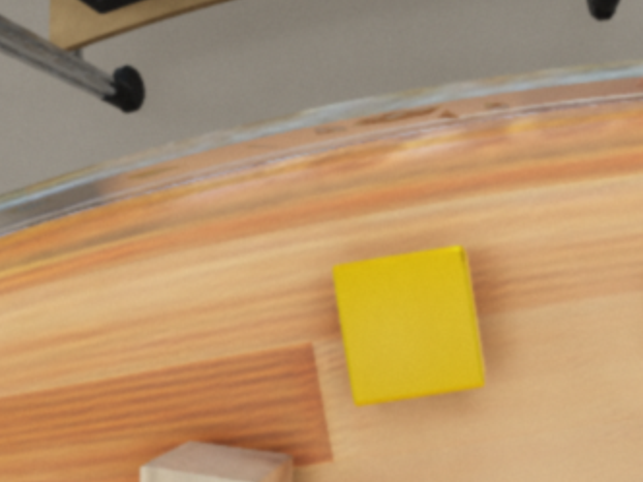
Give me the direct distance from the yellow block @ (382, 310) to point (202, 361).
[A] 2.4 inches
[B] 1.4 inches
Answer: A
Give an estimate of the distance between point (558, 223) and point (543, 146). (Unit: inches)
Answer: 0.8 inches
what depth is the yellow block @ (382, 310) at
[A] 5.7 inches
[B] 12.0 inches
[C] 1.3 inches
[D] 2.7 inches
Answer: A
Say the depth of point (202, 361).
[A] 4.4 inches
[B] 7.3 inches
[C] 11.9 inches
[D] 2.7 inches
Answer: B
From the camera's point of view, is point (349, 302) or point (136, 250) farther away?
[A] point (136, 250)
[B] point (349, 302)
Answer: A
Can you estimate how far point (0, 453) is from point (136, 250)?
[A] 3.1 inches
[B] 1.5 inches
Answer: A
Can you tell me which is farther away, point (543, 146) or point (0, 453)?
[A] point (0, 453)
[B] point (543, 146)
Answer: A
